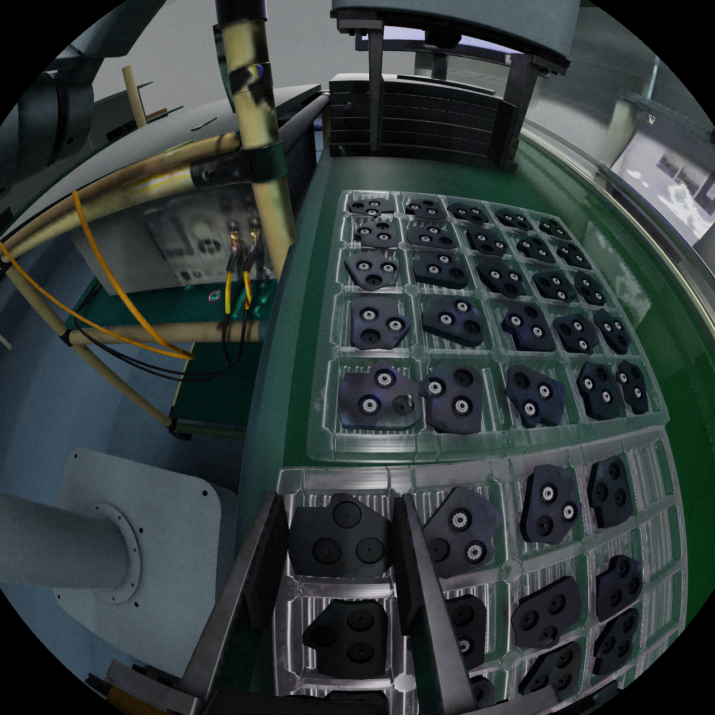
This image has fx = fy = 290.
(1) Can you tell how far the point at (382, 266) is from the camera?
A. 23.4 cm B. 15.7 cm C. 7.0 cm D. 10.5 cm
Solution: A
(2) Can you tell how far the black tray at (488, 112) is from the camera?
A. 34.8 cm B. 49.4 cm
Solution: A
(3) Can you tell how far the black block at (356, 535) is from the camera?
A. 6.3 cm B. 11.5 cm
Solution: B
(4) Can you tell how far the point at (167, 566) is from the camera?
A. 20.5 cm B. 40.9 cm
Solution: B
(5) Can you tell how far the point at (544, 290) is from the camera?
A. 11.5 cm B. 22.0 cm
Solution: B
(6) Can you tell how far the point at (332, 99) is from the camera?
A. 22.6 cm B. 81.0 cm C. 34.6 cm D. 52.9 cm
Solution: C
